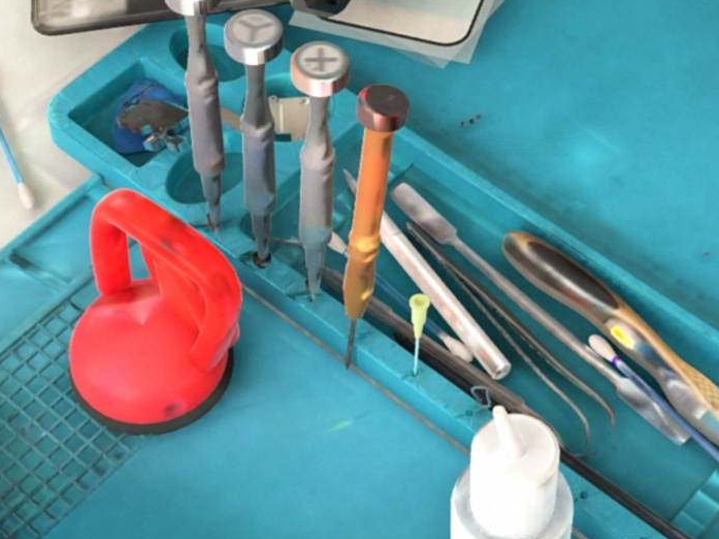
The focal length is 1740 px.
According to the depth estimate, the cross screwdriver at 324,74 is twenty-one inches from the camera.
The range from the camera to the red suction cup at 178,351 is twenty-four inches.
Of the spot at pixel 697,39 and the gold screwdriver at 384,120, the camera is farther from the spot at pixel 697,39.
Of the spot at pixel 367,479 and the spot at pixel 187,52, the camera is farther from the spot at pixel 187,52.
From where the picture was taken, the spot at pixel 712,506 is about twenty-three inches away.
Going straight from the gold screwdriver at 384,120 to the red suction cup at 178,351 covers five inches.
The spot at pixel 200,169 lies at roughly twenty-four inches from the camera.
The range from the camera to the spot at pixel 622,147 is twenty-seven inches.
